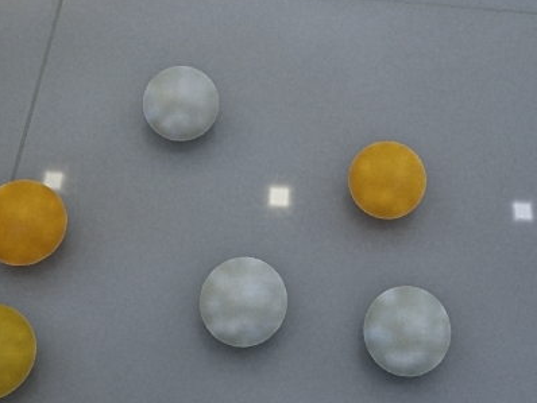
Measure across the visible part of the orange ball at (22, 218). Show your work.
Actual span ≈ 3.9 cm
Opposite edges: (22, 180), (22, 265)
Span in the image = 265 - 180 = 85 px
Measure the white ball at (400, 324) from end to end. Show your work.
Actual span ≈ 3.9 cm
Opposite edges: (375, 299), (438, 362)
Span in the image = √((438 - 375)² + (362 - 299)²) = 89 px
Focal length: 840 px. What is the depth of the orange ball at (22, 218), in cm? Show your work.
Depth = focal length · actual span / span in the image = 840 · 3.9 / 85 = 38.5 cm
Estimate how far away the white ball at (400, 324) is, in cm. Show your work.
Depth = focal length · actual span / span in the image = 840 · 3.9 / 89 = 36.8 cm
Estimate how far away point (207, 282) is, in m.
0.39
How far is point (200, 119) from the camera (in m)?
0.44
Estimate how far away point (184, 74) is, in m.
0.44
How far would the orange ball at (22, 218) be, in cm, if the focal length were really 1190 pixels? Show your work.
Depth = focal length · actual span / span in the image = 1190 · 3.9 / 85 = 54.6 cm
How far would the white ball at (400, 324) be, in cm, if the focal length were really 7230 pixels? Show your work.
Depth = focal length · actual span / span in the image = 7230 · 3.9 / 89 = 316.8 cm
